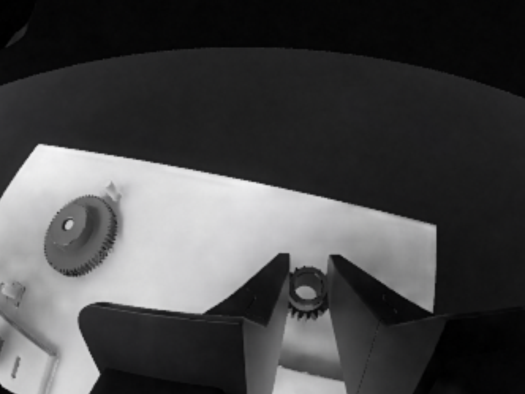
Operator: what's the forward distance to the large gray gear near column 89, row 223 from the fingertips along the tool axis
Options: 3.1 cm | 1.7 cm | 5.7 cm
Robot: 5.7 cm
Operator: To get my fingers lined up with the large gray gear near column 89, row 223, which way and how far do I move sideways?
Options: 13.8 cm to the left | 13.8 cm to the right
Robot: 13.8 cm to the left
